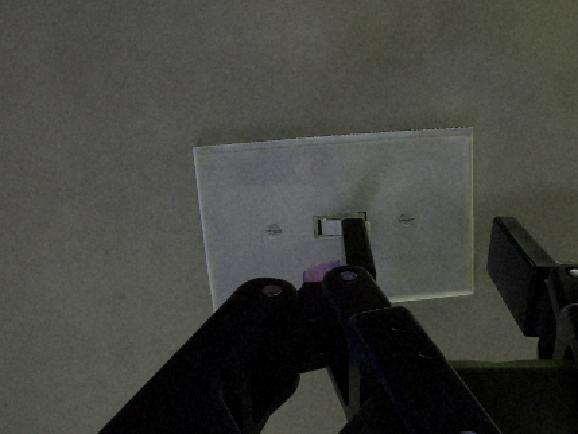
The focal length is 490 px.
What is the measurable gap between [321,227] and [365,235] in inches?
3.07

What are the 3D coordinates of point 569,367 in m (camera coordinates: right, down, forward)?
(0.053, 0.028, 0.088)

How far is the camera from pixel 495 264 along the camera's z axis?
6.02 inches

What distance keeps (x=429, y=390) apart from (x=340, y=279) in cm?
4.5

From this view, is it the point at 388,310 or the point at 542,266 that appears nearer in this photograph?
the point at 388,310

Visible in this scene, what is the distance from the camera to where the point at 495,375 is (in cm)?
8.7

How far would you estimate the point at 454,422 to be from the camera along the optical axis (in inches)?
2.69

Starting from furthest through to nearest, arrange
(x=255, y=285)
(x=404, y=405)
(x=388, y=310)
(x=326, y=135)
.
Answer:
(x=326, y=135) → (x=255, y=285) → (x=388, y=310) → (x=404, y=405)

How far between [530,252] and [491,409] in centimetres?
6.4

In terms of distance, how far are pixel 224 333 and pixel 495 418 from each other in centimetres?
5.2

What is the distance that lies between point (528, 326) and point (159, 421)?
0.098m

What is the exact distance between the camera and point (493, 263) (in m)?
0.154

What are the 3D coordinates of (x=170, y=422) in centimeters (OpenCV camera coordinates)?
(-1.8, 3.2, 7.9)

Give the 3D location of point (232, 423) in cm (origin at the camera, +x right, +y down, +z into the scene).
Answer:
(-0.9, 3.2, 7.9)

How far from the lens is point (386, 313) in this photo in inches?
3.74

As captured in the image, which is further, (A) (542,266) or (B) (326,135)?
(B) (326,135)

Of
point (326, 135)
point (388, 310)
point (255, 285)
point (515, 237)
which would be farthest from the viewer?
point (326, 135)

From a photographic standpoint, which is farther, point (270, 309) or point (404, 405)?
point (270, 309)

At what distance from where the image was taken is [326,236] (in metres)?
0.223

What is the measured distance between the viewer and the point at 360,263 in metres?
0.129

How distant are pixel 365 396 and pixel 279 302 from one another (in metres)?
0.027

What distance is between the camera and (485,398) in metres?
0.082

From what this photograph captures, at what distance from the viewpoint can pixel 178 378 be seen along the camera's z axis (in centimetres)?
8.9
